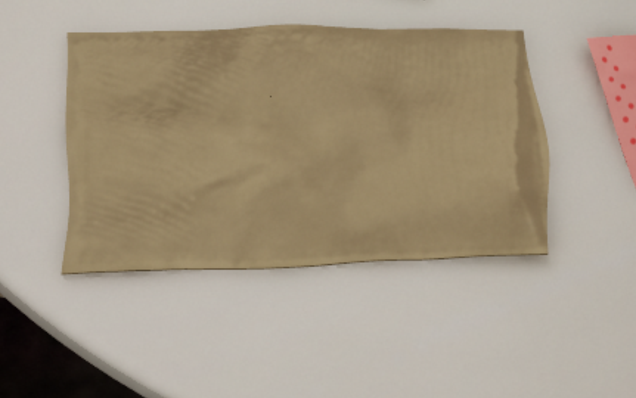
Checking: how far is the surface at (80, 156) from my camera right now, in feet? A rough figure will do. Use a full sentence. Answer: From the viewpoint of this photo, the surface at (80, 156) is 4 feet away.
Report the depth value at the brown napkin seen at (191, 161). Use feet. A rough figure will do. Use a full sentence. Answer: Looking through the camera, the brown napkin seen at (191, 161) is about 4 feet away.
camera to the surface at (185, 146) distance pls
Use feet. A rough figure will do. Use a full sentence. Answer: From the look of it, the surface at (185, 146) is 4 feet from the camera.
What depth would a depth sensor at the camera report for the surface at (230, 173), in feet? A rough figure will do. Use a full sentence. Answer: The estimated depth of the surface at (230, 173) from the camera is 4 feet.
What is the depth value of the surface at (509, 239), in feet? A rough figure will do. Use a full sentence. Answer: The distance from the camera to the surface at (509, 239) is 4 feet.
